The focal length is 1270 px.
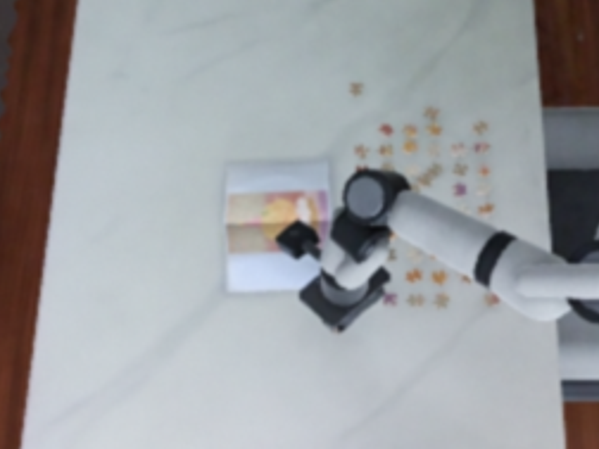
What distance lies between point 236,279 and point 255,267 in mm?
31

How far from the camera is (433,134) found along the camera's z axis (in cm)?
184.4

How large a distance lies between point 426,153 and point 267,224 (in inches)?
9.97

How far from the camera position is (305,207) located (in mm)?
1794

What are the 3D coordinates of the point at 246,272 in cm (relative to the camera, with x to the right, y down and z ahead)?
(-7.3, 6.6, 175.0)

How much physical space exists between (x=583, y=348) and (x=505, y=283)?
2.011 feet

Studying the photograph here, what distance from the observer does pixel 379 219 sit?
1.424 meters

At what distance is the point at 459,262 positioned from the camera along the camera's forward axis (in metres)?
1.377

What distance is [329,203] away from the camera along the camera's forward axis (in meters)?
1.796

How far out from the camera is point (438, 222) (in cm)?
139.0

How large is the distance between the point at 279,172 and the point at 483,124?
30.4 centimetres

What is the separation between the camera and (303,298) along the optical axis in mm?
1567

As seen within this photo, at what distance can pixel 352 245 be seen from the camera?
57.83 inches

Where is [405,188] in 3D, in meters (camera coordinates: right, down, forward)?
(0.120, -0.040, 1.448)

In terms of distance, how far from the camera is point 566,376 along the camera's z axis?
1.933 metres

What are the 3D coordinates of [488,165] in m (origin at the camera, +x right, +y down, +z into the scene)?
(0.269, -0.084, 1.814)
